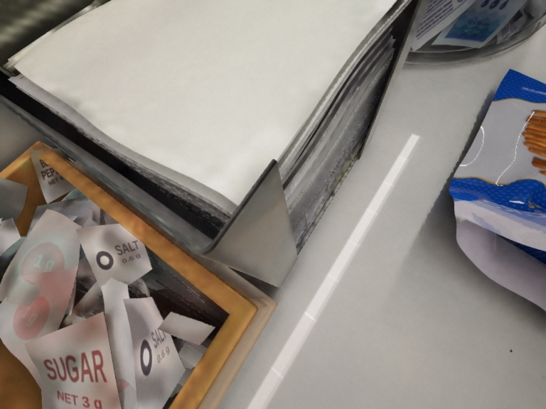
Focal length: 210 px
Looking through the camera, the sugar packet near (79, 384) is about 7.6 cm away.
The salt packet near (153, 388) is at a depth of 7.2 cm.
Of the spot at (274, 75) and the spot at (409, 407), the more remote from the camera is the spot at (409, 407).
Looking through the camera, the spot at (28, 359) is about 8.5 cm away.
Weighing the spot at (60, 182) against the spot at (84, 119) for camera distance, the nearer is the spot at (84, 119).
